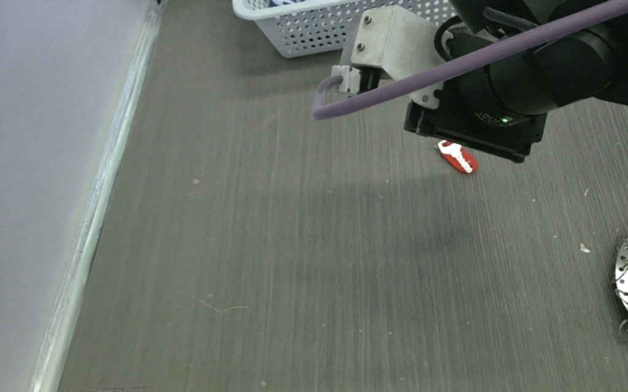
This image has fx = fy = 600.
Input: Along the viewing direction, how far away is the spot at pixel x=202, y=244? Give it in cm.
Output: 64.6 cm.
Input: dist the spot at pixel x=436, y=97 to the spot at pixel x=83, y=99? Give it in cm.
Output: 50.0 cm.
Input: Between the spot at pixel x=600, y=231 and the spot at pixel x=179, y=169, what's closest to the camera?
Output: The spot at pixel x=600, y=231.
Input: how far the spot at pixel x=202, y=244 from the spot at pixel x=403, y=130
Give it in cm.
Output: 25.8 cm.
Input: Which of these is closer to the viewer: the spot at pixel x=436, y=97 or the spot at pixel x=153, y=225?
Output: The spot at pixel x=436, y=97.
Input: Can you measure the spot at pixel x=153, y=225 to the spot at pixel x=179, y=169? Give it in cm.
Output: 7.9 cm.
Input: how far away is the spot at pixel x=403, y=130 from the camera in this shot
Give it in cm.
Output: 68.1 cm.
